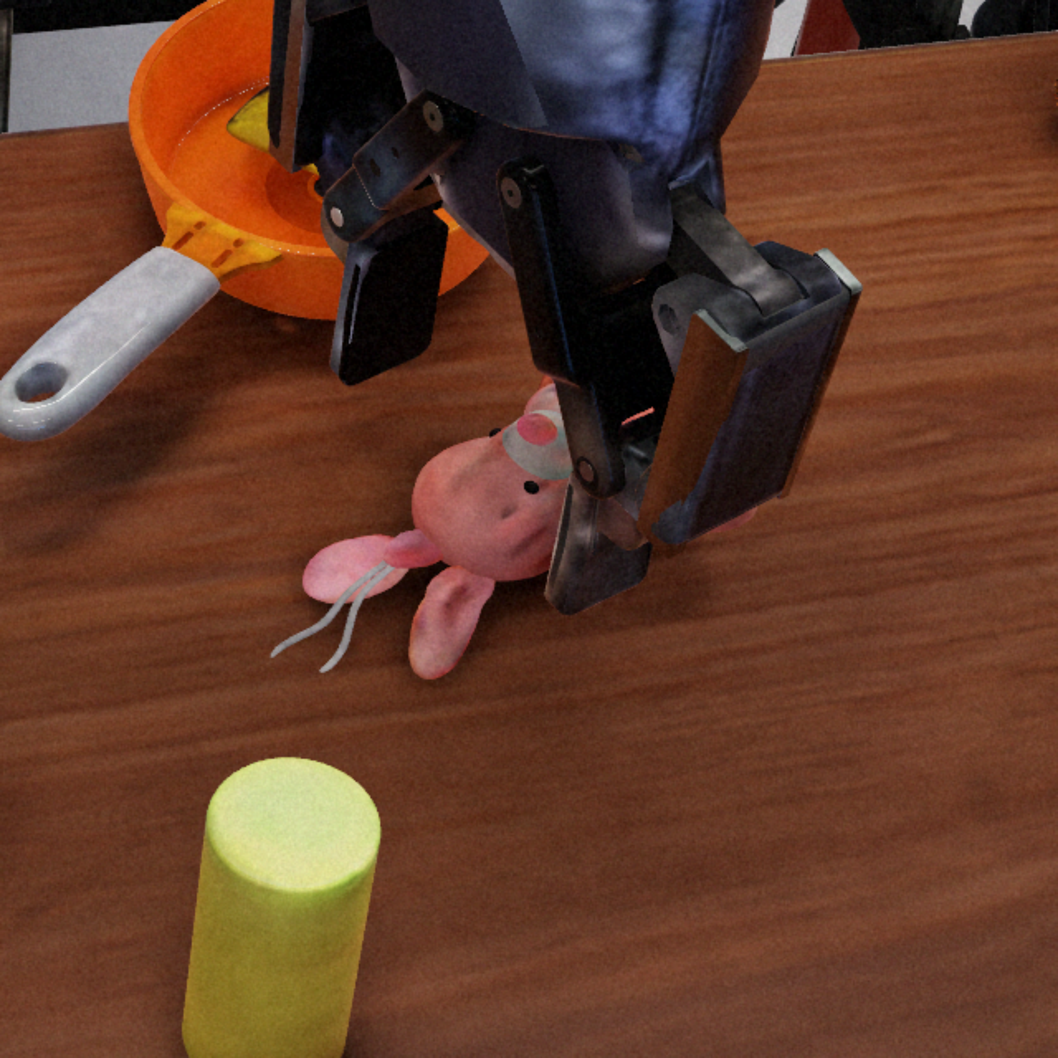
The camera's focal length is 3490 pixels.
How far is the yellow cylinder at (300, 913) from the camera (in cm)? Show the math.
Actual size ≈ 2.9 cm
Opposite edges: (196, 902), (365, 921)
Size in the image = √((365 − 196)² + (921 − 902)²) = 170 px
Distance from the camera = focal length × actual size ÷ size in the image = 3490 × 2.9 ÷ 170 = 59.5 cm
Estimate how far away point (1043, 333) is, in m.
0.80
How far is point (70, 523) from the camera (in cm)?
71.4
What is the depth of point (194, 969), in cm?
61.0
